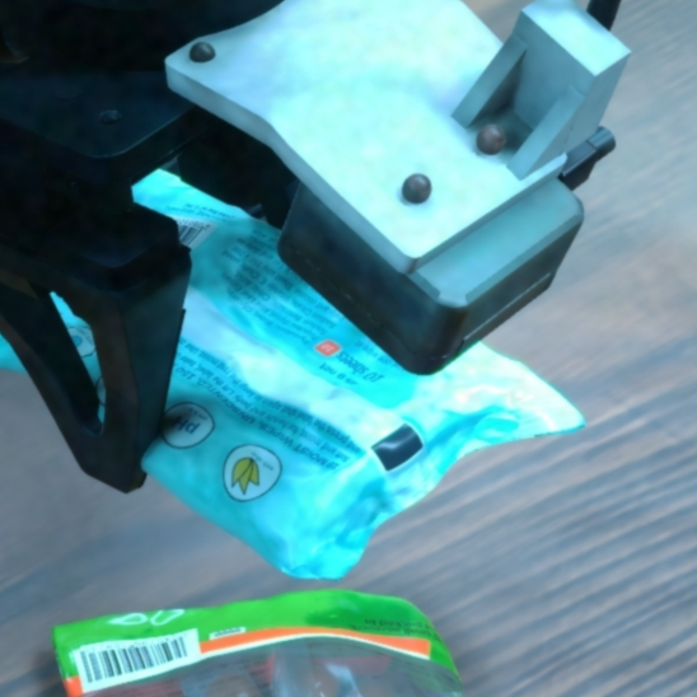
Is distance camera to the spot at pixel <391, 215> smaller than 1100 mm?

Yes.

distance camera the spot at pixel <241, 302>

642 mm.

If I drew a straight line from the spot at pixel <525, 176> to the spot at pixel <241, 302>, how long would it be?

122 mm.

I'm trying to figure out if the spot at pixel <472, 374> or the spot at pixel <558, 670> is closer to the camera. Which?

The spot at pixel <472, 374>.

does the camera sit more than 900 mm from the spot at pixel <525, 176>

No.

